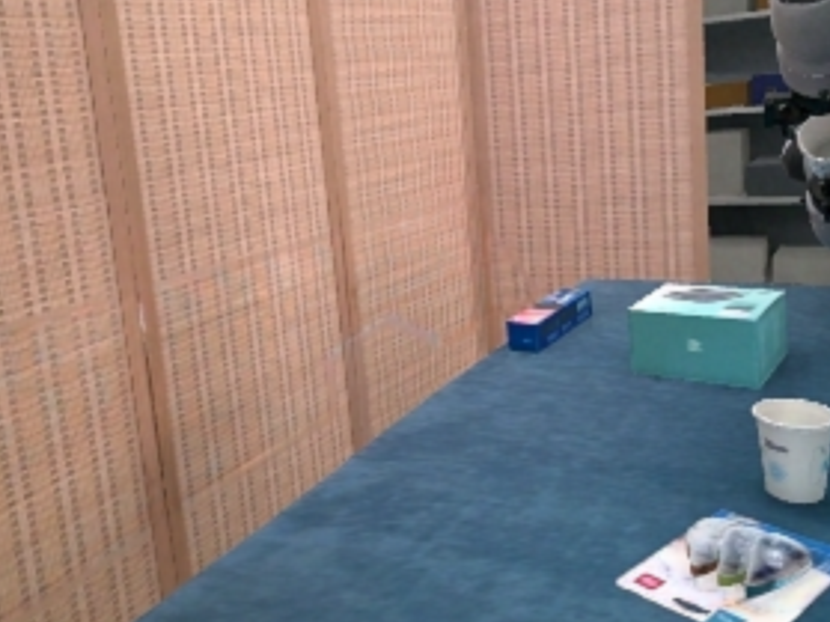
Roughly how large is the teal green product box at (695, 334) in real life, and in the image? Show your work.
Physical size ≈ 21.3 cm
Edges: (627, 331), (785, 340)
Size in the image = √((785 - 627)² + (340 - 331)²) = 158 px
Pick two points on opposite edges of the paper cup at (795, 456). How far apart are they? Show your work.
Physical size ≈ 10.1 cm
Edges: (795, 398), (795, 502)
Size in the image = 502 - 398 = 104 px
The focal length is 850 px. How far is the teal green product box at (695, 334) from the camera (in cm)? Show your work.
Depth = focal length × physical size / size in the image = 850 × 21.3 / 158 = 114.6 cm
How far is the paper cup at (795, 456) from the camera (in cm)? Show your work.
Depth = focal length × physical size / size in the image = 850 × 10.1 / 104 = 82.5 cm
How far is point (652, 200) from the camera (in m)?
1.870
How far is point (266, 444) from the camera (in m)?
1.457
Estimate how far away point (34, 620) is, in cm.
107.5
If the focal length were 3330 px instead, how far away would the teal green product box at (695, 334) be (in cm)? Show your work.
Depth = focal length × physical size / size in the image = 3330 × 21.3 / 158 = 448.9 cm
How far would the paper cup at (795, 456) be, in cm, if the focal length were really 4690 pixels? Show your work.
Depth = focal length × physical size / size in the image = 4690 × 10.1 / 104 = 455.5 cm
